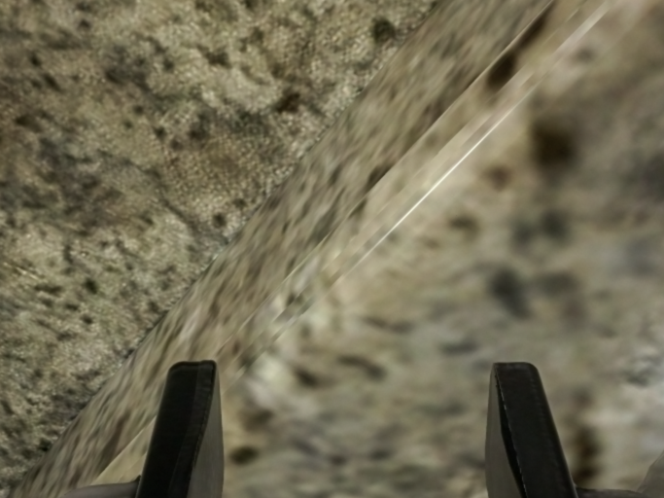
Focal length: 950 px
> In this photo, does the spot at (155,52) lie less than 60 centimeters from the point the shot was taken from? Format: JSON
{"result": true}
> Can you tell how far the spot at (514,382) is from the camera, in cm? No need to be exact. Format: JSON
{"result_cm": 14}
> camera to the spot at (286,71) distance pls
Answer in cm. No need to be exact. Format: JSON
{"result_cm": 32}
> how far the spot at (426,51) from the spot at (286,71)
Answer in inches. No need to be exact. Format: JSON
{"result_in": 2}
